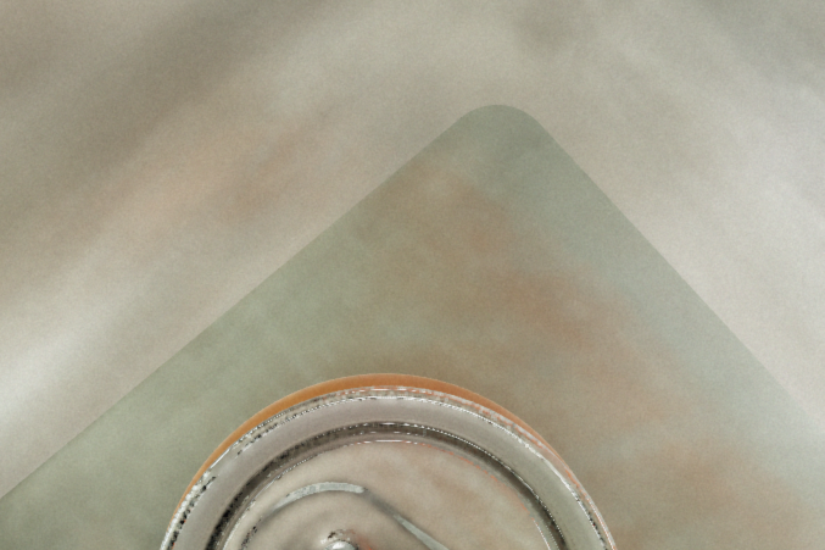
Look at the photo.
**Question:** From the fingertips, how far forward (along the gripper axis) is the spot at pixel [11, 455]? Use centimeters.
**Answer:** 7.5 centimeters

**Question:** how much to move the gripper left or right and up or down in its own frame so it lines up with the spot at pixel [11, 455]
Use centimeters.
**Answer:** 8.1 centimeters to the left / 3.7 centimeters down

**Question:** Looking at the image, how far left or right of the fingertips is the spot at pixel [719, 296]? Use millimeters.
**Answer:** 91 millimeters to the right

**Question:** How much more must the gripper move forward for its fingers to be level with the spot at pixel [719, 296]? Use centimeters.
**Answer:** 9.4 centimeters

